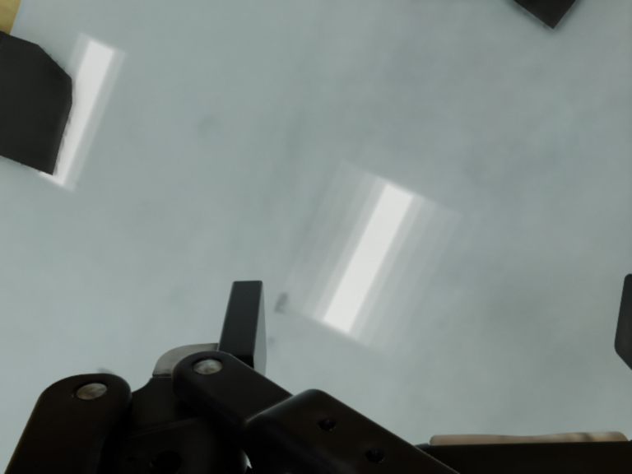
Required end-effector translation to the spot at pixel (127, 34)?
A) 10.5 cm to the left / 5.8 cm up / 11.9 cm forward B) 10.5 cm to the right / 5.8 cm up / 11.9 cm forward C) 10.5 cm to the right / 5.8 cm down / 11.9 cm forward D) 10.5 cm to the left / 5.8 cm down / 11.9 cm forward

A)

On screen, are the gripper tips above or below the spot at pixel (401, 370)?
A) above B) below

A)

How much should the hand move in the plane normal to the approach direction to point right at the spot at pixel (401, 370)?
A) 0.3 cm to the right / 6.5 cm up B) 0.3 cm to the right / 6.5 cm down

B)

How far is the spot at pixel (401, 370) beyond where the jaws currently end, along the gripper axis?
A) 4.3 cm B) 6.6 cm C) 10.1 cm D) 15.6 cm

B)

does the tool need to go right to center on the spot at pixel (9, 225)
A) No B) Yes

A)

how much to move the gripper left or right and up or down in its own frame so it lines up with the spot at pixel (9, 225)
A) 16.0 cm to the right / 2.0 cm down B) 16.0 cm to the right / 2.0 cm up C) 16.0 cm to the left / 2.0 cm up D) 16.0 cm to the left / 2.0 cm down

D)

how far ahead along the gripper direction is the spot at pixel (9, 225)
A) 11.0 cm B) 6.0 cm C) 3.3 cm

A)

